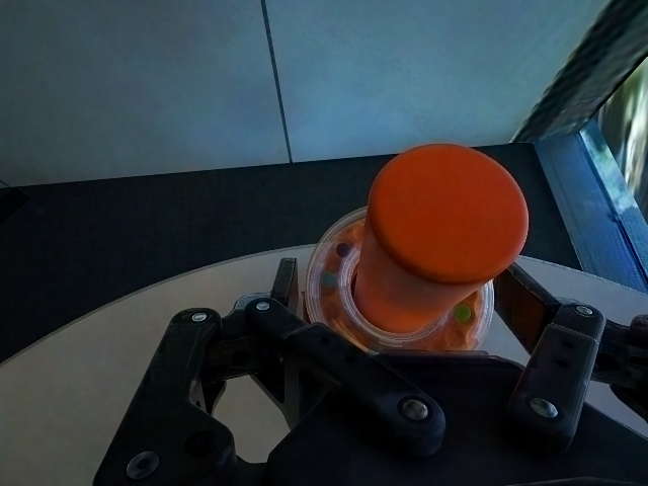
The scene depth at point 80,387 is 0.258 m.
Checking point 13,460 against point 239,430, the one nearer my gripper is point 239,430.
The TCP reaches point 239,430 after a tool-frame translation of 0.089 m to the left, 0.136 m down and 0.022 m forward.
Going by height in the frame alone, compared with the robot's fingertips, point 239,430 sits lower.
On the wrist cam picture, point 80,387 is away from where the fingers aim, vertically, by 0.119 m down.
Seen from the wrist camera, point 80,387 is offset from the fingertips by 0.205 m to the left.
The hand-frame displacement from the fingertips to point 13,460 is 0.237 m to the left, 0.150 m down and 0.009 m forward.
